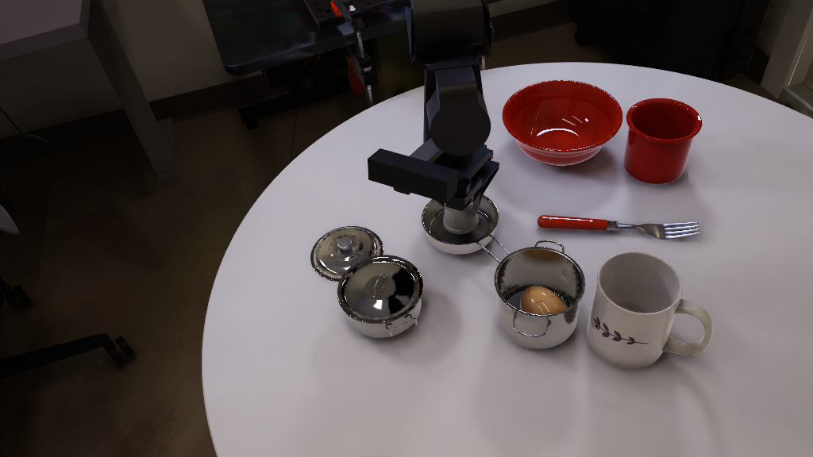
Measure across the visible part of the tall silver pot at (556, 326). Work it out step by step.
Real size: about 9.1 cm
Opposite edges: (497, 298), (584, 290)
Size in the image = sqrt((584 - 497)^2 + (298 - 290)^2) = 87 px
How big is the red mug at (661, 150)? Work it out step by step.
Real size: about 11.4 cm
Opposite edges: (658, 184), (666, 98)
Size in the image = sqrt((666 - 658)^2 + (184 - 98)^2) = 86 px
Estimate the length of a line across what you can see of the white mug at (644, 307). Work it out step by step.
Real size: about 11.7 cm
Opposite edges: (630, 251), (657, 359)
Size in the image = sqrt((657 - 630)^2 + (359 - 251)^2) = 111 px
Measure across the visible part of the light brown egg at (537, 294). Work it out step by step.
Real size: about 3.6 cm
Opposite edges: (520, 305), (548, 289)
Size in the image = sqrt((548 - 520)^2 + (305 - 289)^2) = 32 px
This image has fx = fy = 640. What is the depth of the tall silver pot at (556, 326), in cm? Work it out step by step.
Distance from the camera = focal length * real size / size in the image = 640 * 9.1 / 87 = 66.9 cm
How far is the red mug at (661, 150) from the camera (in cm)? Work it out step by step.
Distance from the camera = focal length * real size / size in the image = 640 * 11.4 / 86 = 84.8 cm
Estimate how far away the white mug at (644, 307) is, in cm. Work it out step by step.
Distance from the camera = focal length * real size / size in the image = 640 * 11.7 / 111 = 67.5 cm
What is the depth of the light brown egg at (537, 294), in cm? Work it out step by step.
Distance from the camera = focal length * real size / size in the image = 640 * 3.6 / 32 = 72.0 cm
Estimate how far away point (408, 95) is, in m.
1.06
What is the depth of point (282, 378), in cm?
71.7
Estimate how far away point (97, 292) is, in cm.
181.7
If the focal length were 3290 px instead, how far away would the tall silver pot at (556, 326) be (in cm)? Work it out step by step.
Distance from the camera = focal length * real size / size in the image = 3290 * 9.1 / 87 = 344.1 cm
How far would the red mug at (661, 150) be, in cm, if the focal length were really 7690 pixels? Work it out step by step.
Distance from the camera = focal length * real size / size in the image = 7690 * 11.4 / 86 = 1019.4 cm
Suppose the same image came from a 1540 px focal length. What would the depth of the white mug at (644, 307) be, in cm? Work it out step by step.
Distance from the camera = focal length * real size / size in the image = 1540 * 11.7 / 111 = 162.3 cm
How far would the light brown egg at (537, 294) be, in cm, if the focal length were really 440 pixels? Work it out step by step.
Distance from the camera = focal length * real size / size in the image = 440 * 3.6 / 32 = 49.5 cm
